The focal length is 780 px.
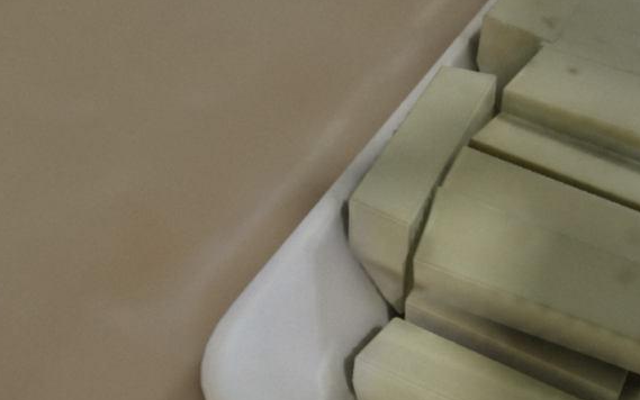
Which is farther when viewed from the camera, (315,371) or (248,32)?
(248,32)

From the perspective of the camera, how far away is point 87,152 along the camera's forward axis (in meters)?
0.250

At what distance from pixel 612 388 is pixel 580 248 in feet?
0.091

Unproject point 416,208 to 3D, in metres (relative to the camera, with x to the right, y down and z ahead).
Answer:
(0.021, 0.002, 0.168)

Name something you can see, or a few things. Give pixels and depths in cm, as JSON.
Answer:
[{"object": "pale rectangular block", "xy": [627, 300], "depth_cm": 15.0}]

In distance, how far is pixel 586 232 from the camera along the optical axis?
0.162 metres

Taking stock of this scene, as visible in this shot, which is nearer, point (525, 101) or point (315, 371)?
point (315, 371)

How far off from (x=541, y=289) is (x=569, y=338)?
1.1 centimetres

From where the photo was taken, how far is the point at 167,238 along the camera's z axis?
8.65 inches

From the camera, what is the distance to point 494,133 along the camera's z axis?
0.188 metres

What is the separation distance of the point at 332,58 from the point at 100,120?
0.084m

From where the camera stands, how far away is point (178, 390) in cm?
18.3

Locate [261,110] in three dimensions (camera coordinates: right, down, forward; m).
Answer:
(-0.019, -0.030, 0.261)

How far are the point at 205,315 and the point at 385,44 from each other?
0.440ft

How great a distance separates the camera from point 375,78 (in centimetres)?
27.1

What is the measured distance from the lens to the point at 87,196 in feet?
0.769

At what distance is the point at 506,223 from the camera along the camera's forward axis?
164mm

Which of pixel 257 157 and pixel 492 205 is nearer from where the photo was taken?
pixel 492 205
